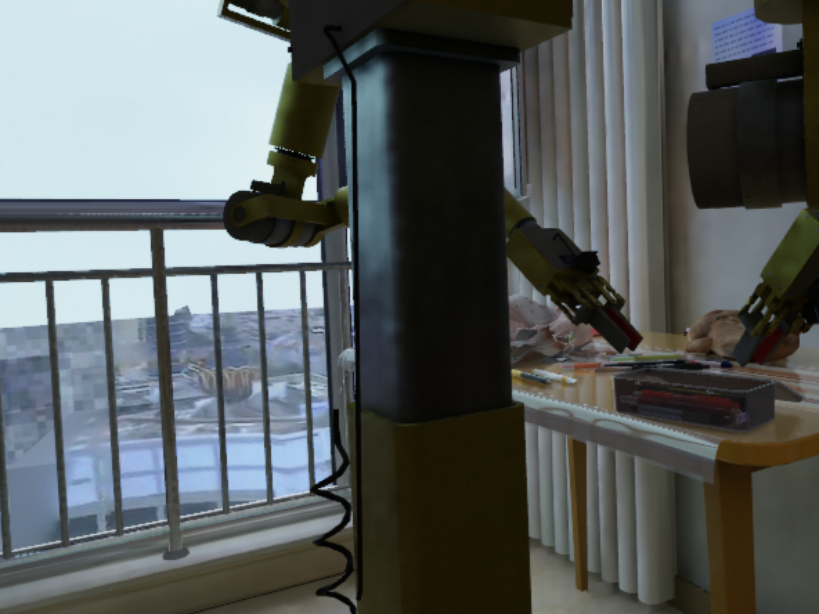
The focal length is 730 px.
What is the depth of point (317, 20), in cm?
72.7
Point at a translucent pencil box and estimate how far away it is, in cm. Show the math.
Location: (695, 400)
Edges: (614, 390), (774, 407)
Span in the image = √((774 - 614)² + (407 - 390)²) = 161 px
Real span ≈ 19.2 cm
Distance = focal length × real span / span in the image = 730 × 19.2 / 161 = 87.1 cm
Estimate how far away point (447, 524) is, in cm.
67.5
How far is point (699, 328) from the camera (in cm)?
140.9
